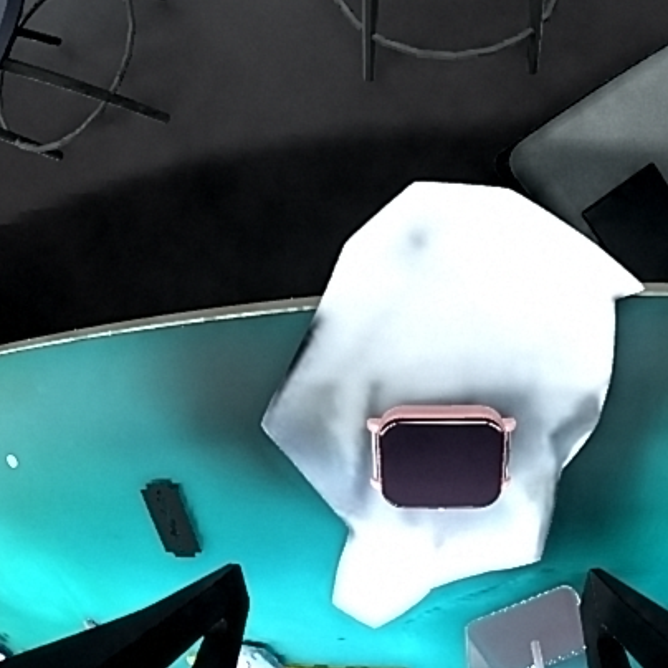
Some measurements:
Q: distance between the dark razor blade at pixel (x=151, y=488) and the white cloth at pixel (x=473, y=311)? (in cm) 16.4 cm
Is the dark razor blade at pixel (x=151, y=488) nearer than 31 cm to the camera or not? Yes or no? yes
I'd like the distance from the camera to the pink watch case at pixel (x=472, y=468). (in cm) 16.5 cm
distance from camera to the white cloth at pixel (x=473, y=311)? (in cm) 16.5 cm
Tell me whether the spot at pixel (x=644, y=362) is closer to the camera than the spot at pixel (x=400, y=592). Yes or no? yes
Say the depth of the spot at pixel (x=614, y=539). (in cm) 17.8 cm
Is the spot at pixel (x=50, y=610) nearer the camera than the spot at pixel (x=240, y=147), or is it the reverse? the spot at pixel (x=50, y=610)
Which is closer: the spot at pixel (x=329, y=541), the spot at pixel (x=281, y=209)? the spot at pixel (x=329, y=541)
